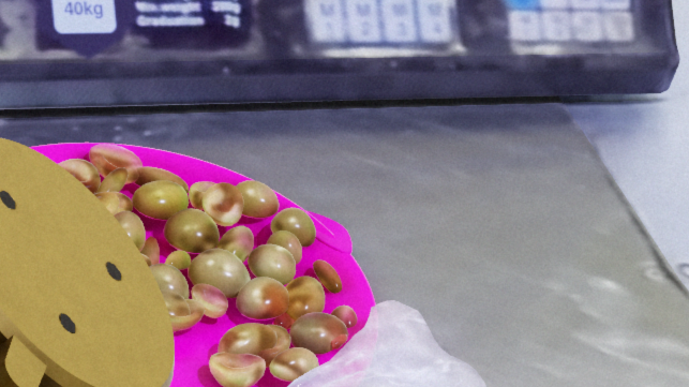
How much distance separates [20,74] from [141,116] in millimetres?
64

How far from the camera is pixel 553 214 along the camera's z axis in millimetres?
1331

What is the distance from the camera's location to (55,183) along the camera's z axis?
632 mm

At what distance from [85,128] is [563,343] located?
0.210 metres

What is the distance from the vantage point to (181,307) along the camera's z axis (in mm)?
1183

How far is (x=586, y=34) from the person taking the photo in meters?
1.401

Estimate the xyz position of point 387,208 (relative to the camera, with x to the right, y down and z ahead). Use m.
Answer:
(0.017, 0.006, 1.304)

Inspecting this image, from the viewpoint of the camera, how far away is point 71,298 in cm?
61.0

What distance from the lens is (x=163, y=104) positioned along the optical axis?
1.316 metres

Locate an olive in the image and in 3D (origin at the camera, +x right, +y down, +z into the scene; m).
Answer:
[199, 233], at (-0.054, 0.015, 1.222)

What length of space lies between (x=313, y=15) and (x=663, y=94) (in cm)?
18.5

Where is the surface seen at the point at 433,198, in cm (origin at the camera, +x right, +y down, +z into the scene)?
(3.6, 0.2, 131.9)

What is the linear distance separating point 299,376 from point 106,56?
0.192m

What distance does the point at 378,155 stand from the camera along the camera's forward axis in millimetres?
1337

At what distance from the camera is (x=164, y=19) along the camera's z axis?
51.52 inches
